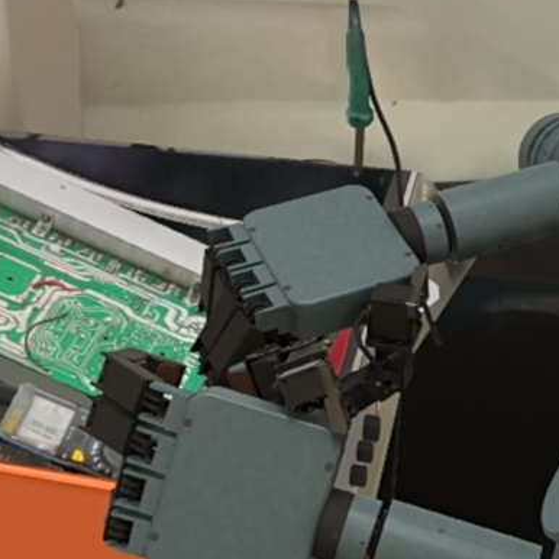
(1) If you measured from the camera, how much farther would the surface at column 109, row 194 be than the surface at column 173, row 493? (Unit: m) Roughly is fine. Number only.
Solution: 0.6
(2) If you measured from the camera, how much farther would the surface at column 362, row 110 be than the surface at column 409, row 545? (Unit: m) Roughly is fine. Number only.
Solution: 0.6
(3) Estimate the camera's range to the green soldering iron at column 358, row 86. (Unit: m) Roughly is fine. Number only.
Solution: 1.7
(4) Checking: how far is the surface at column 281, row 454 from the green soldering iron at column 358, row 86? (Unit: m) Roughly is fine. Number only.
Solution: 0.6
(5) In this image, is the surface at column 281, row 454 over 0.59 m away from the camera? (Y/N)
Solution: Y.
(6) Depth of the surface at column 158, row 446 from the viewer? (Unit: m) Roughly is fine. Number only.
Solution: 1.2
